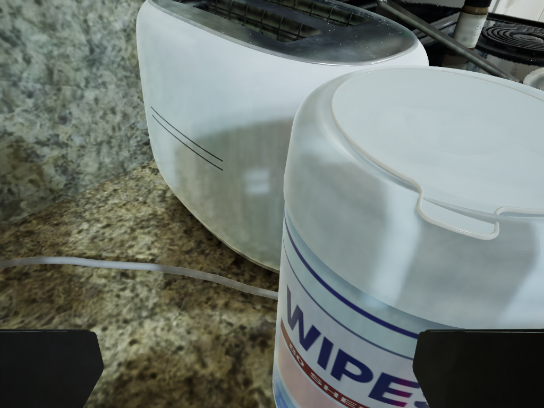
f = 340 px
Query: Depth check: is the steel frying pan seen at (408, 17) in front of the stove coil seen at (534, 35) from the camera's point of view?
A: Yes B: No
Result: A
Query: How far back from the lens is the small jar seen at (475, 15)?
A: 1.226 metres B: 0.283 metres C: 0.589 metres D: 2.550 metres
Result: C
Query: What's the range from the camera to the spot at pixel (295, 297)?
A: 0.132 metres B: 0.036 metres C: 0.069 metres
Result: A
